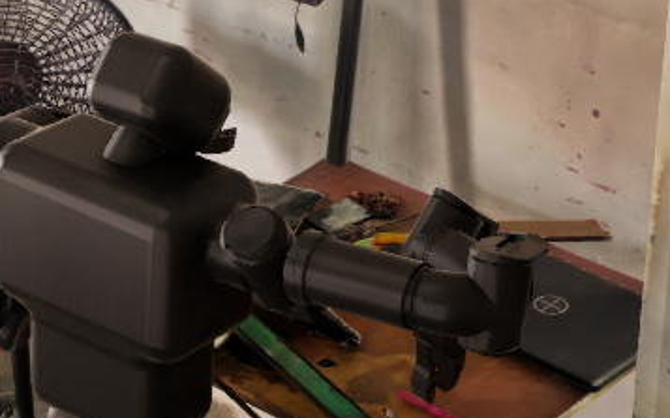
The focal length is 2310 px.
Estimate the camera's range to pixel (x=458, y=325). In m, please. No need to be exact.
~2.8m
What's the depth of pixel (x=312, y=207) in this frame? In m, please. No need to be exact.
~3.7m
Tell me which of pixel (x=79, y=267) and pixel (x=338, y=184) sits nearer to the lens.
pixel (x=79, y=267)
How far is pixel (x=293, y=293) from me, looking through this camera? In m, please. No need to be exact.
~2.8m
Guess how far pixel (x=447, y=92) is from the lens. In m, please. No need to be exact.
~3.9m
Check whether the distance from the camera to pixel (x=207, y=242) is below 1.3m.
no
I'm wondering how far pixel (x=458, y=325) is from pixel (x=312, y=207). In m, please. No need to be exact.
~0.9m
